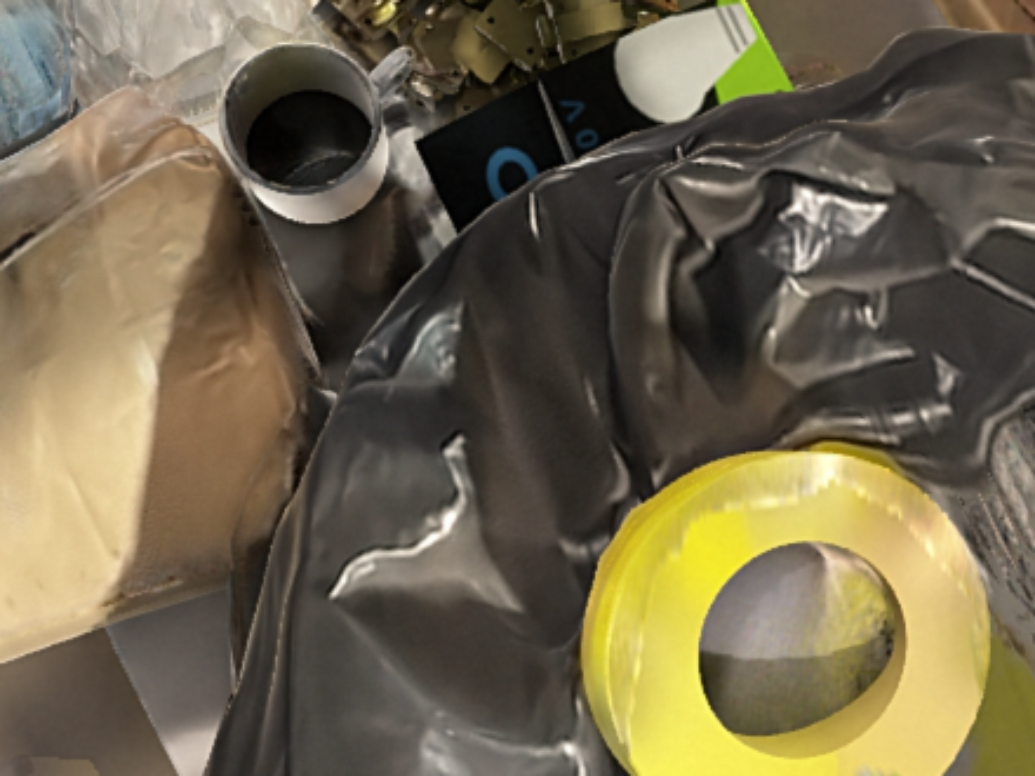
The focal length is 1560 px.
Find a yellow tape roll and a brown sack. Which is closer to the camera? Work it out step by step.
Yellow tape roll: at (662, 685), depth ≈ 55.1 cm
Brown sack: at (27, 417), depth ≈ 71.7 cm
Depths: 55.1 < 71.7
Closer to the camera: yellow tape roll
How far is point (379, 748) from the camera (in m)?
0.606
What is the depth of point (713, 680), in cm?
59.4
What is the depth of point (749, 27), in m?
0.851
